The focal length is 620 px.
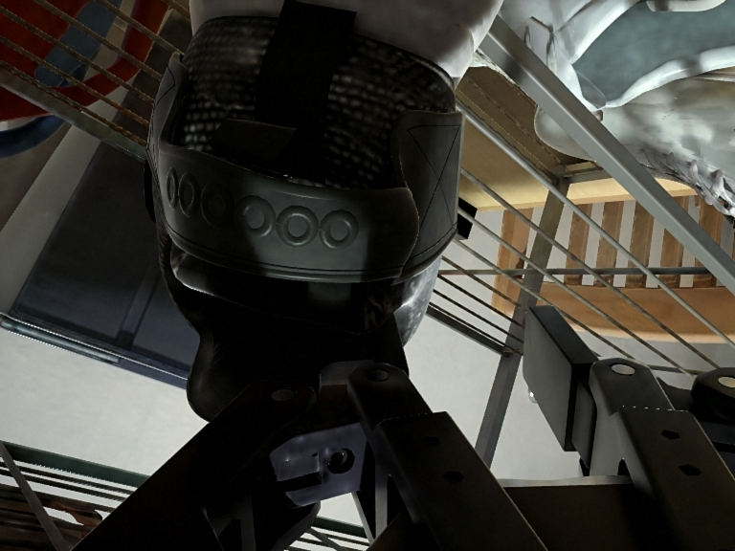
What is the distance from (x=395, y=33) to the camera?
0.397ft

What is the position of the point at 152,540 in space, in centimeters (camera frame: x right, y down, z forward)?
(-2.7, 3.4, 7.9)

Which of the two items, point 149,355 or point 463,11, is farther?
point 149,355

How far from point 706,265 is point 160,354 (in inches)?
20.40

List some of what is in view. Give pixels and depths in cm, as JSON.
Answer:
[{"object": "metal shoe rack", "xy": [685, 227], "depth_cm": 25.6}]

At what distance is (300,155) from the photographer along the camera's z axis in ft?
0.388

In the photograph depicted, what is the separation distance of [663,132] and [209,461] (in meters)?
0.426

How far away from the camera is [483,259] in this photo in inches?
14.63

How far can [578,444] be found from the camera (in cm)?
13.1

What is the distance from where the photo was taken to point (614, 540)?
0.270 feet

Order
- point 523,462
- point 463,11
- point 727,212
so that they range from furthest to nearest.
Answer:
point 523,462 → point 727,212 → point 463,11

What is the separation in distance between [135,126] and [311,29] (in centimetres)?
54.6

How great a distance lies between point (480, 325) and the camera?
1.205 m

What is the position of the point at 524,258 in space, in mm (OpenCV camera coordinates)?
(88, -9, 346)

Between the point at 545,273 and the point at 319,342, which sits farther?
the point at 545,273

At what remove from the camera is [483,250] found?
1205 mm

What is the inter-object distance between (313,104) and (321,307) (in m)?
0.039

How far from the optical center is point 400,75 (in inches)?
4.83
